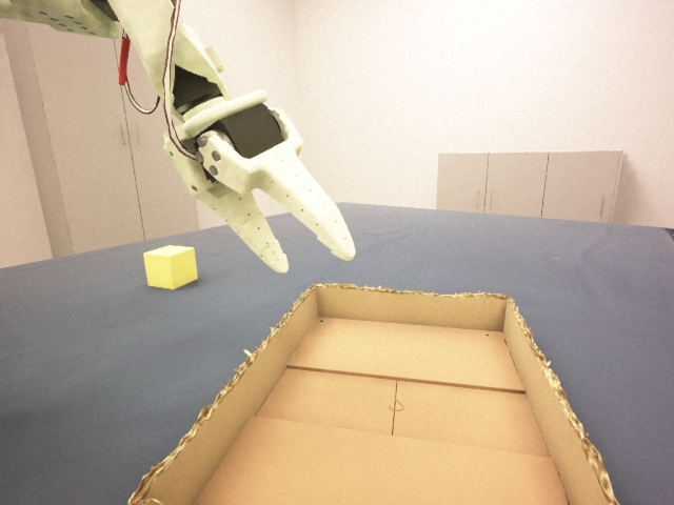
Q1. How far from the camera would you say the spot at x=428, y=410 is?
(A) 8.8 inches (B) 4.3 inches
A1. A

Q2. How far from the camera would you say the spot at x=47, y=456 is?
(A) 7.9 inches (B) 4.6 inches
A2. A

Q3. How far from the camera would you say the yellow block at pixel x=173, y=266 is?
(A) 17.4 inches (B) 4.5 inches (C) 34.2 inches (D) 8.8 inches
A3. A

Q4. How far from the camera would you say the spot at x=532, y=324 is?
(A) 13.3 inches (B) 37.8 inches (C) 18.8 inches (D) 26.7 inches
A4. A

